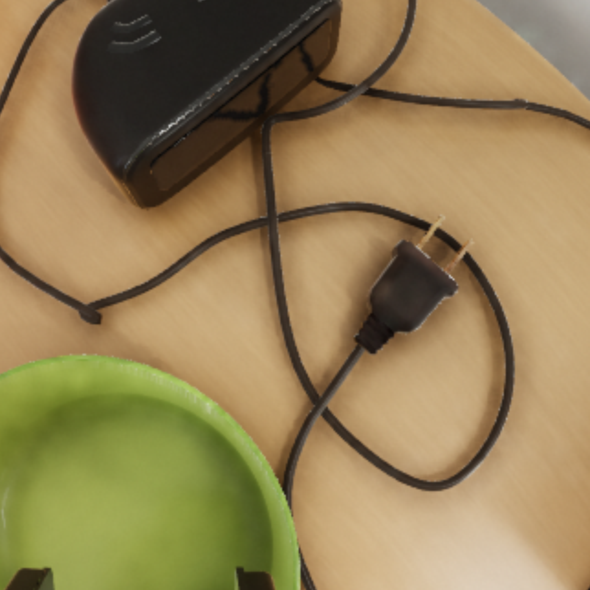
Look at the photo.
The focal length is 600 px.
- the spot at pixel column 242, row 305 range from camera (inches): 8.1
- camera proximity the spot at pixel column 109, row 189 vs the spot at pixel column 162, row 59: spot at pixel column 162, row 59
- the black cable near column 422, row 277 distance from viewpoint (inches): 7.6
